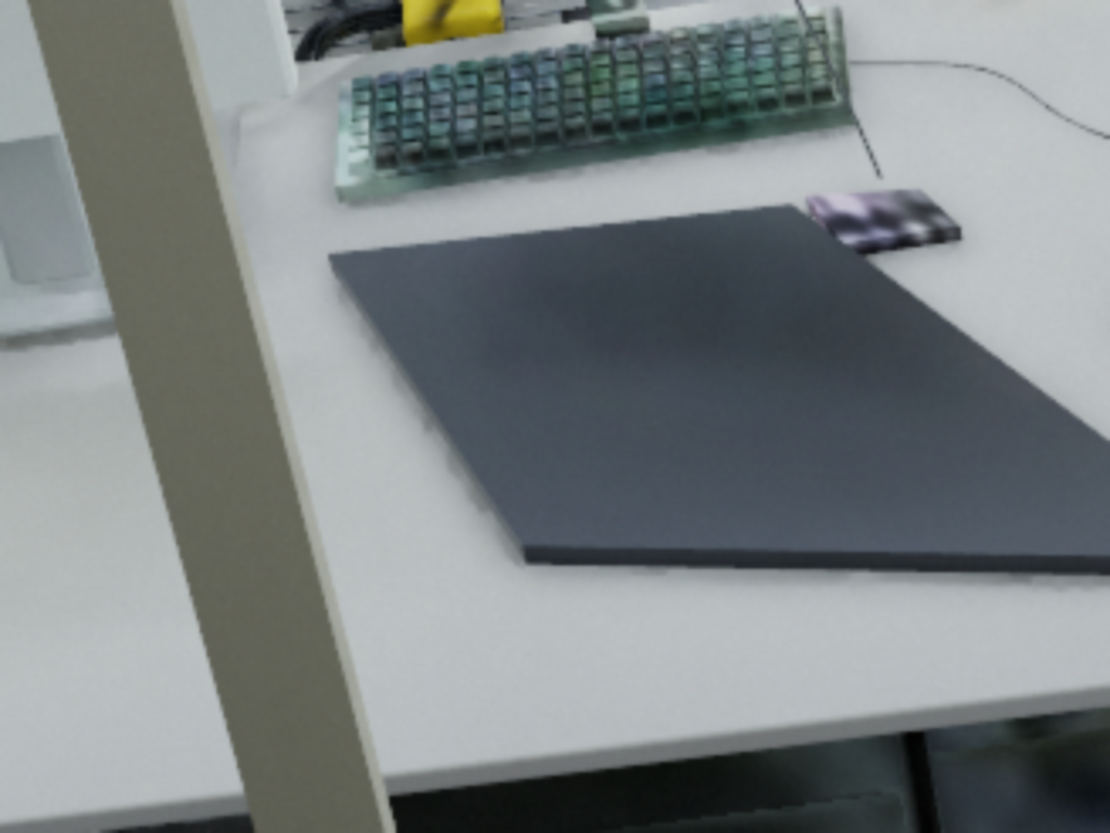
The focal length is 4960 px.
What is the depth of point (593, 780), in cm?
344.0
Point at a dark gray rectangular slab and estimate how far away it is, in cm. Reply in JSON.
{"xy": [560, 408], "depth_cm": 316.4}
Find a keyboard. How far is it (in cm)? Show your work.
Location: (536, 103)
Endpoints: (338, 140), (849, 63)
Size in pixels = √((849 - 338)² + (140 - 63)²) = 517 px
Real size ≈ 35.8 cm
Depth = focal length × real size / size in pixels = 4960 × 35.8 / 517 = 343.5 cm
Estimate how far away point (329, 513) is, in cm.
314.9
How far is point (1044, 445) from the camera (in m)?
3.026
